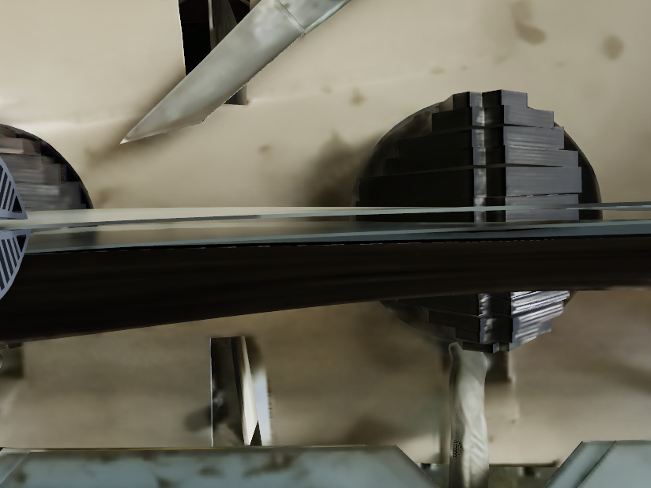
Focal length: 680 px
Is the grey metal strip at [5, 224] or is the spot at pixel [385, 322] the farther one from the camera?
The spot at pixel [385, 322].
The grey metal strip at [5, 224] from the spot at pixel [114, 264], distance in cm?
3.3 centimeters.
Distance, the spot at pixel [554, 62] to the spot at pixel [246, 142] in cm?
12.0 centimeters.
